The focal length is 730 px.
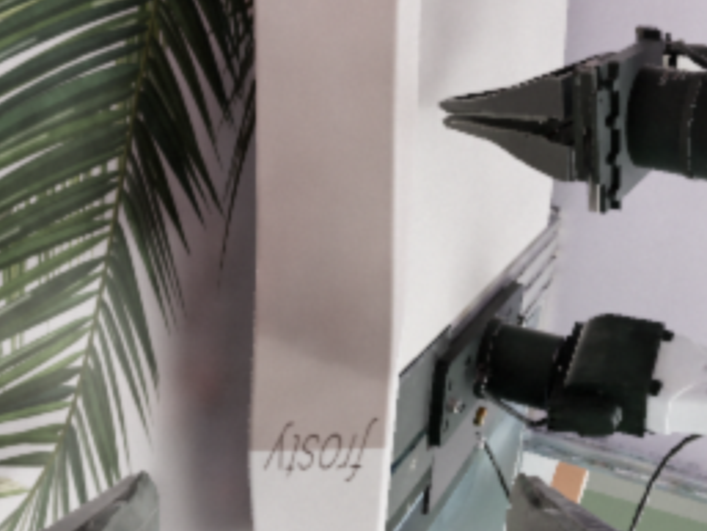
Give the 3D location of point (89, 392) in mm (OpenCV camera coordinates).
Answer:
(-60, 27, 157)

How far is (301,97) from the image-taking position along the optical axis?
14.1cm

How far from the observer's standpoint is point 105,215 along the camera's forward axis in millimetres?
155

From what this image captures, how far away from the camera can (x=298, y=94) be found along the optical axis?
14.1 cm

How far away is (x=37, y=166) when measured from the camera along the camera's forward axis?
0.136 metres

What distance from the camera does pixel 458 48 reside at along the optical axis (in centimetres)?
44.7

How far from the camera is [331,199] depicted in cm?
14.8

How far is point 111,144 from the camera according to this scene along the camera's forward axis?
0.504ft

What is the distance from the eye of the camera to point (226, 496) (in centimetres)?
21.9

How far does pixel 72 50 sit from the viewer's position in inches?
5.50

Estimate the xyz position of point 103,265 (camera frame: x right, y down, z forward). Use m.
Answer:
(-0.055, -0.001, 0.156)
